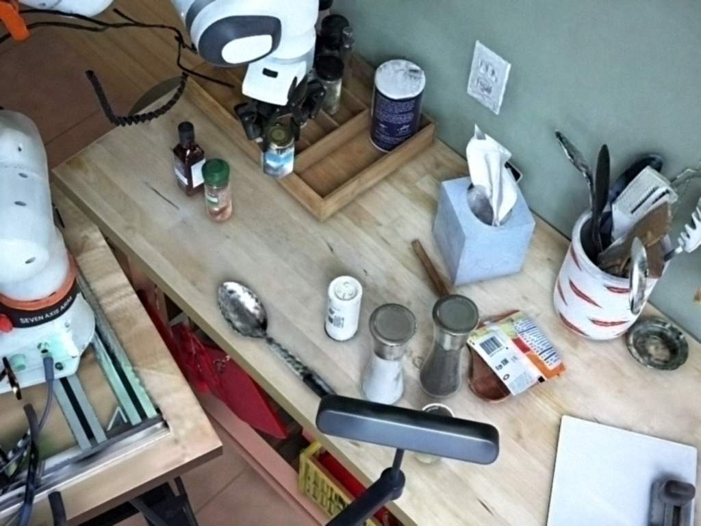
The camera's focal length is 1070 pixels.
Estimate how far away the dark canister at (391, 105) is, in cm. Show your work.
Physical size ≈ 8.1 cm
Edges: (371, 104), (420, 108)
Apparent size = √((420 − 371)² + (108 − 104)²) = 49 px
Depth = focal length × physical size / apparent size = 1070 × 8.1 / 49 = 176.9 cm
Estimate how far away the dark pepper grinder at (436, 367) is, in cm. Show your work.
Physical size ≈ 5.7 cm
Edges: (423, 364), (461, 374)
Apparent size = √((461 − 423)² + (374 − 364)²) = 39 px
Depth = focal length × physical size / apparent size = 1070 × 5.7 / 39 = 156.4 cm
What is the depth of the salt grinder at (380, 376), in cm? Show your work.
Physical size ≈ 5.8 cm
Edges: (363, 373), (403, 381)
Apparent size = √((403 − 363)² + (381 − 373)²) = 41 px
Depth = focal length × physical size / apparent size = 1070 × 5.8 / 41 = 151.4 cm
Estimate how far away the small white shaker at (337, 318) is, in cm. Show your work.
Physical size ≈ 4.7 cm
Edges: (326, 317), (357, 320)
Apparent size = √((357 − 326)² + (320 − 317)²) = 31 px
Depth = focal length × physical size / apparent size = 1070 × 4.7 / 31 = 162.2 cm
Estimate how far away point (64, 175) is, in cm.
177.4
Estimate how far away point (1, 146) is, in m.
1.340
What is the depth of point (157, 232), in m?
1.721
